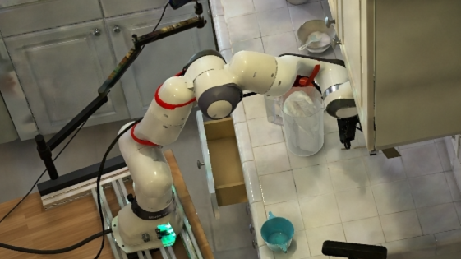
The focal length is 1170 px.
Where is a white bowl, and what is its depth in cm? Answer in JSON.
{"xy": [318, 26], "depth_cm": 386.5}
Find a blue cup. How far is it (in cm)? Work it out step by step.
Location: (281, 235)
Endpoints: (270, 248), (284, 217)
Size in the image = sqrt((284 - 270)^2 + (248 - 217)^2) = 34 px
True size ≈ 9.9 cm
Depth = focal length * true size / size in the image = 1170 * 9.9 / 34 = 340.7 cm
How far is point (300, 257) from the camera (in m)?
3.424
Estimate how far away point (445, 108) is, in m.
2.917
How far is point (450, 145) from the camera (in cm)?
349.9
